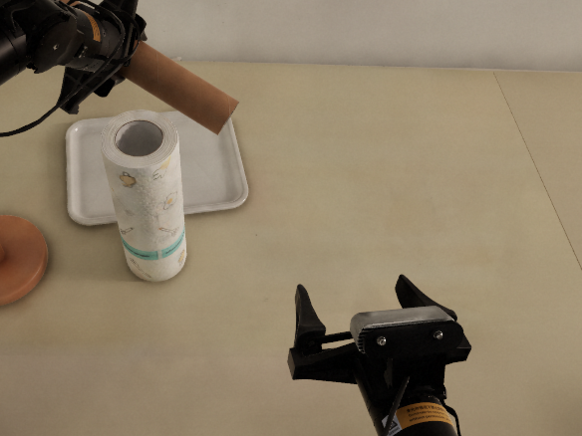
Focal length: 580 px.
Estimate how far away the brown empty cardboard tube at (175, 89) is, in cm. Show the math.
Real span: about 4.9 cm
Edge pixels: (167, 103), (188, 69)
Span in pixels = sqrt((188 - 167)^2 + (103 - 69)^2) = 40 px
Distance from the camera = focal length * real span / span in pixels = 580 * 4.9 / 40 = 71.0 cm
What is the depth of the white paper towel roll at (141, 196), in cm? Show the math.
Real span: about 7.9 cm
Edge pixels: (113, 203), (182, 187)
Span in pixels = sqrt((182 - 113)^2 + (203 - 187)^2) = 71 px
Distance from the camera = focal length * real span / span in pixels = 580 * 7.9 / 71 = 64.5 cm
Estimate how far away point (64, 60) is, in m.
0.532
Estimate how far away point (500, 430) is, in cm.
68.9
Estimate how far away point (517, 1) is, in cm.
95.0
